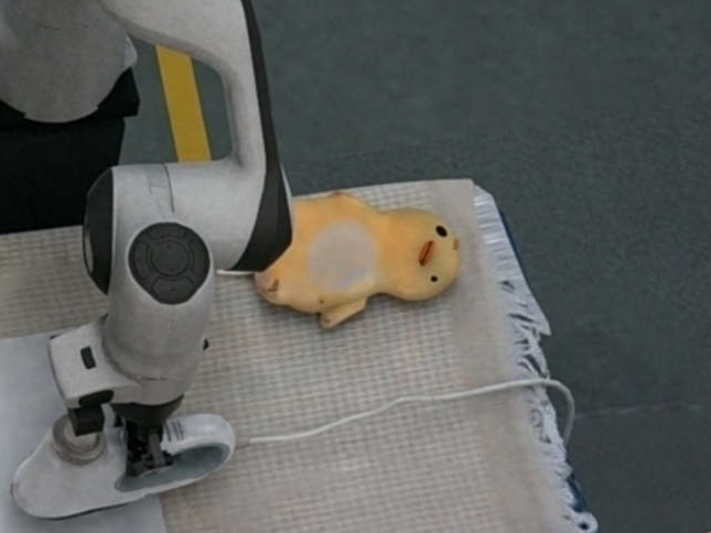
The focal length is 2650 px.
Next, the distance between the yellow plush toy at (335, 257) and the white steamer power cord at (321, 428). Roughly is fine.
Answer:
0.2 metres.
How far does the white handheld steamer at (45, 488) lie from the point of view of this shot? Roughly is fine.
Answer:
2.5 metres.
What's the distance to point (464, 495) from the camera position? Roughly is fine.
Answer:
2.6 metres.
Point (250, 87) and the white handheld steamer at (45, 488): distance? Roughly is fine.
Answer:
0.5 metres.
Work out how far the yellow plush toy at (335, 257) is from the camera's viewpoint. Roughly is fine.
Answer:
2.7 metres.
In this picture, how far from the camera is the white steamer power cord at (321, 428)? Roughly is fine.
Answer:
2.6 metres.
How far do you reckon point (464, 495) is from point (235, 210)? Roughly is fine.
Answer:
0.5 metres.
